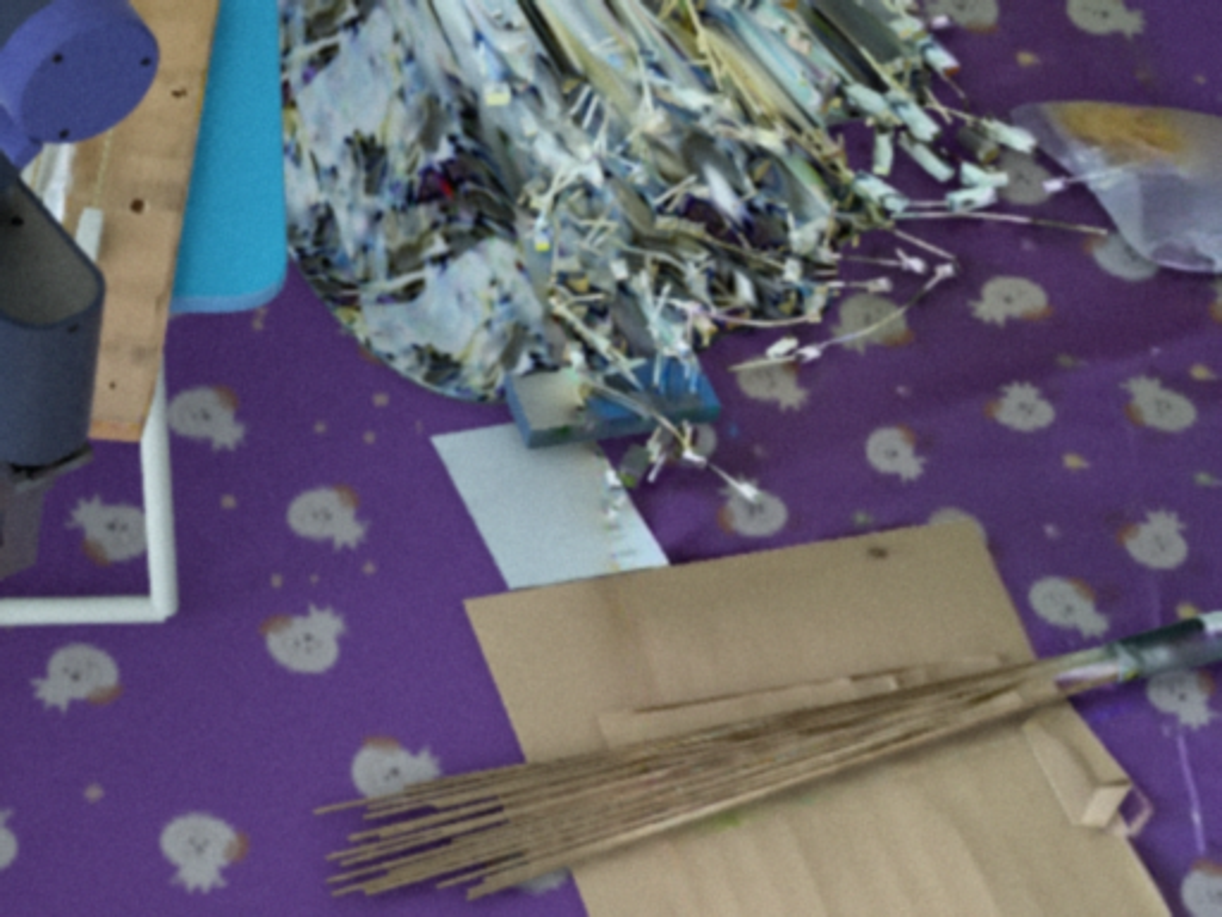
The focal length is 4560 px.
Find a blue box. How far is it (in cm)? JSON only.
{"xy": [538, 411], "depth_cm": 250.2}
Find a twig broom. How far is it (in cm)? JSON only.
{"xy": [619, 813], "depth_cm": 232.5}
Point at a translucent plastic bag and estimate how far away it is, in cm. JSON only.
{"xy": [1175, 213], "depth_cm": 267.3}
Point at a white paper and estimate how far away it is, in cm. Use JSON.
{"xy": [528, 500], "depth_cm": 247.7}
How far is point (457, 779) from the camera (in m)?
2.334
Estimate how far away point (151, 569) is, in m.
2.364
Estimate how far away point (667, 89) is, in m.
2.587
